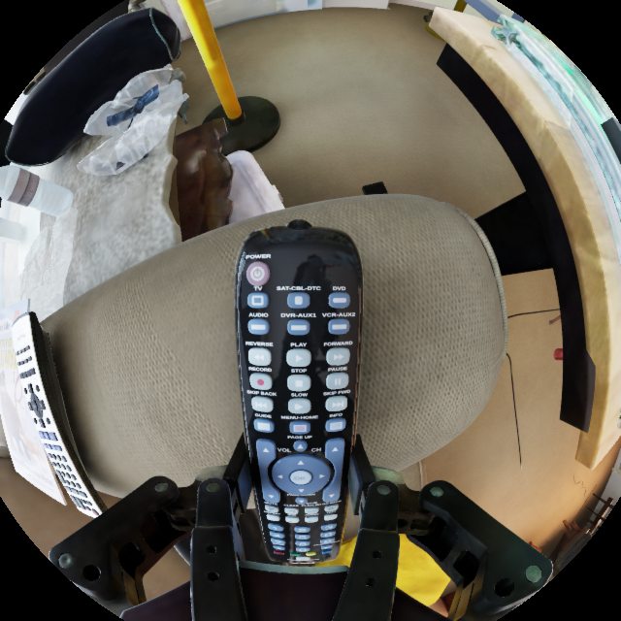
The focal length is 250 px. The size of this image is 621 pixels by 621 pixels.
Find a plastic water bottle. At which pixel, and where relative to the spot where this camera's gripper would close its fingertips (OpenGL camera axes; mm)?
[55,200], offset (-427, 257, -116)

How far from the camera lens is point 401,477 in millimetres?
79

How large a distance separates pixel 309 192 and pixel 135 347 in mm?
850

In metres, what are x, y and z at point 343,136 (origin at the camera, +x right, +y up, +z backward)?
(0.135, 0.705, -0.833)

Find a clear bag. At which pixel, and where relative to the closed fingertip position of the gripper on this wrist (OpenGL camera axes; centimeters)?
(109, 151), offset (-30.4, 31.4, -12.1)

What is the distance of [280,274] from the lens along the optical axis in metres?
0.083

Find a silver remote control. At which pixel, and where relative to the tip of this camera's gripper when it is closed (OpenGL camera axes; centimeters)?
(42, 363), offset (-20.8, 2.9, 0.4)

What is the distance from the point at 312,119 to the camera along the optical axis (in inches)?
32.80

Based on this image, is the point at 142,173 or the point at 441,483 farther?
the point at 142,173

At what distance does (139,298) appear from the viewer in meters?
0.138

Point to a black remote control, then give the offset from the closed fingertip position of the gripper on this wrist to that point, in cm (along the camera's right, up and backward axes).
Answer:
[278, 277], offset (-0.6, 8.2, 3.2)

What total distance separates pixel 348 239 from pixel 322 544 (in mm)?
164

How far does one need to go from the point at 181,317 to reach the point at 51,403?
149 mm

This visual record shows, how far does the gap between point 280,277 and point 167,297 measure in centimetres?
9.3

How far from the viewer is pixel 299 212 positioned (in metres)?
0.159

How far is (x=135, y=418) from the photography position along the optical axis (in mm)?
125

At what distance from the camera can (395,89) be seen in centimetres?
82.1

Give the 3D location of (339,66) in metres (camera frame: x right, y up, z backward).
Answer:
(0.145, 1.234, -0.823)

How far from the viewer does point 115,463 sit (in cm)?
12.8

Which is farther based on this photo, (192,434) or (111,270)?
(111,270)

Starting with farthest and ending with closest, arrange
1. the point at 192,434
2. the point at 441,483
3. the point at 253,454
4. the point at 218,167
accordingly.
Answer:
the point at 218,167
the point at 192,434
the point at 253,454
the point at 441,483
